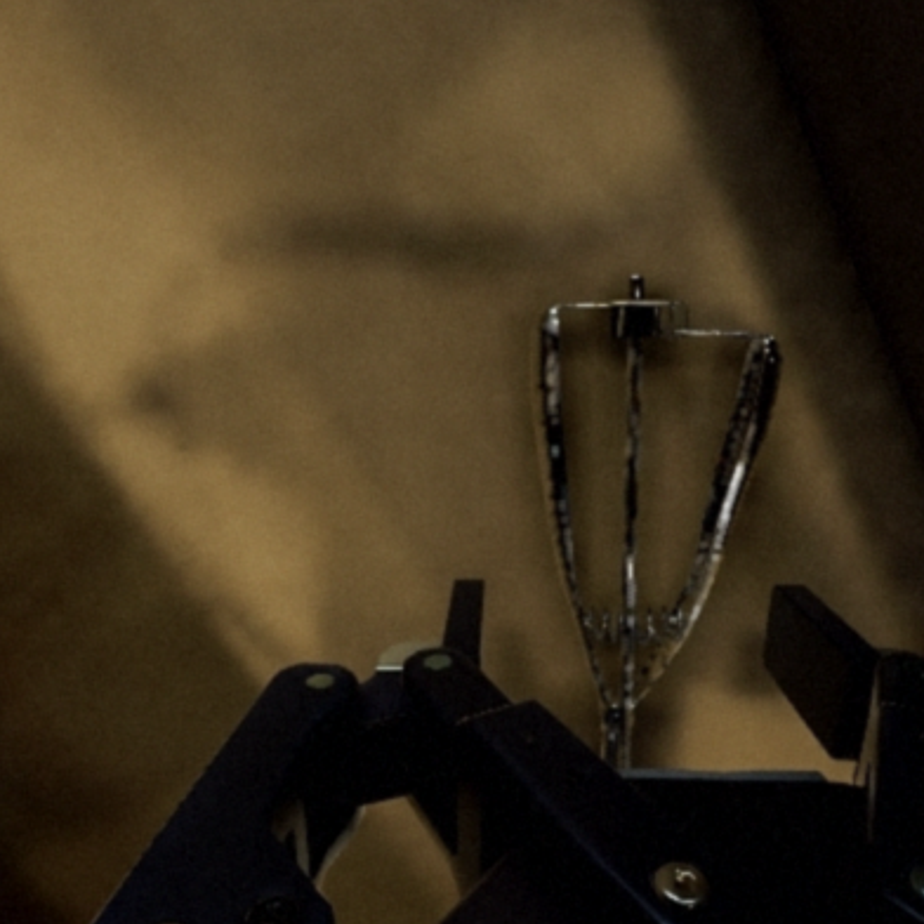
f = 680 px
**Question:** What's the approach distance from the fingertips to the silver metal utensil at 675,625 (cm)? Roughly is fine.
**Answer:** about 3 cm

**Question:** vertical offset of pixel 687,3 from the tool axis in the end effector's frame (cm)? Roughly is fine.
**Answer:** 14 cm up

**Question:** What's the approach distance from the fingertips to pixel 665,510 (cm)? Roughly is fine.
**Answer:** about 4 cm

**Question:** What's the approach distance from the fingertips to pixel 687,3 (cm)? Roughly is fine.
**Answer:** about 3 cm

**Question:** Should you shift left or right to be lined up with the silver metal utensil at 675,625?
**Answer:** right

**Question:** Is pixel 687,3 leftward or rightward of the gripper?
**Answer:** right

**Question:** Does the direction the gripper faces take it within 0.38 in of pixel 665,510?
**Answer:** nope

